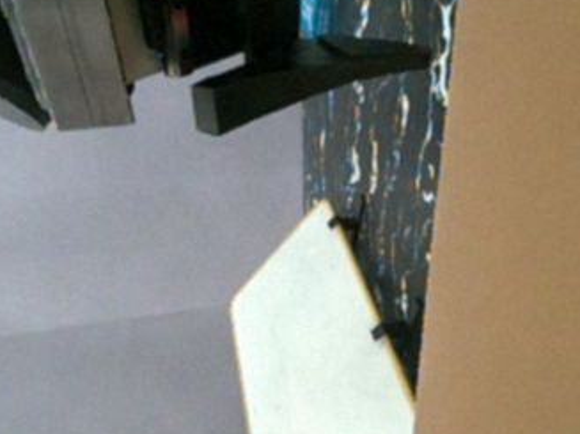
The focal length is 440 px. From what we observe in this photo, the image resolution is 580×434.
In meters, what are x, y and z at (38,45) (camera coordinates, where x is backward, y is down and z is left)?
(-0.140, -0.047, 0.068)

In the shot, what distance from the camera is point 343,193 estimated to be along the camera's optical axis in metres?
0.53

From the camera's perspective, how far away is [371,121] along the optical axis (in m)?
0.43

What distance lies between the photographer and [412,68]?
22.4cm

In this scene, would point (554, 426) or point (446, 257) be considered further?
point (446, 257)

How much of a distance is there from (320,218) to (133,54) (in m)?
0.34

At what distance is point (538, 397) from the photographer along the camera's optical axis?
0.081ft

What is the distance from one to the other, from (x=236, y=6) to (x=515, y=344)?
8.91 inches

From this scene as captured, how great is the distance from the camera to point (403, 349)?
38.9cm

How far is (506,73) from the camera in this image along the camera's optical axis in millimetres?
31

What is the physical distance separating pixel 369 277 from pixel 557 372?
0.46 meters

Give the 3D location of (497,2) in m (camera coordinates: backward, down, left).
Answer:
(-0.032, -0.016, -0.016)

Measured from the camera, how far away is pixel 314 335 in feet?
1.44

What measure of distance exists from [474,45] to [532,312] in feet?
0.08

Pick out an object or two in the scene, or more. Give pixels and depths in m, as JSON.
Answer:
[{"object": "white board", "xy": [318, 325], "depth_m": 0.441}]

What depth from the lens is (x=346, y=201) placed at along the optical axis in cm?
52.3
